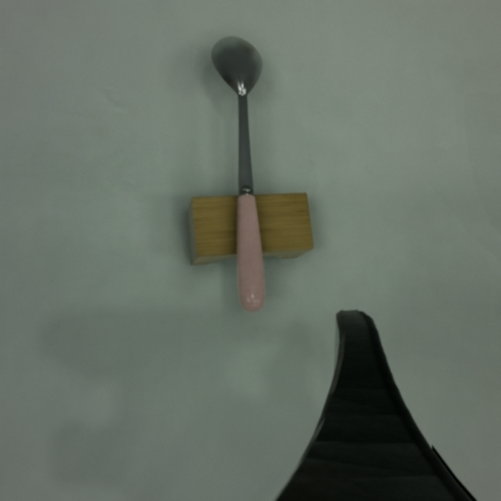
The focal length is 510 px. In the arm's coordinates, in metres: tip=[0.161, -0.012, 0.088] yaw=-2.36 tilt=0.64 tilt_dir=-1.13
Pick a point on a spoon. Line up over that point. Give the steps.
Spoon: at (225, 53)
Spot straight below the gripper: (271, 339)
Gap right in the image ≈ -0.027 m
Gap up in the image ≈ 0.143 m
Image right, in the arm's axes = (cos(yaw), sin(yaw)) = (cos(-2.36), sin(-2.36)) = (-0.710, -0.704)
Image up, in the arm's axes = (-sin(yaw), cos(yaw)) = (0.704, -0.710)
Move = gap right × image right + gap up × image up = -0.027 × (-0.710, -0.704) + 0.143 × (0.704, -0.710) = (0.120, -0.083) m
Target = tip + move = (0.161, -0.012) + (0.120, -0.083) = (0.281, -0.095) m
Distance to move = √(0.120² + (-0.083)²) = 0.146 m
Lined up before moving (within 0.02 m)? 0.146 ≥ 0.02, so no
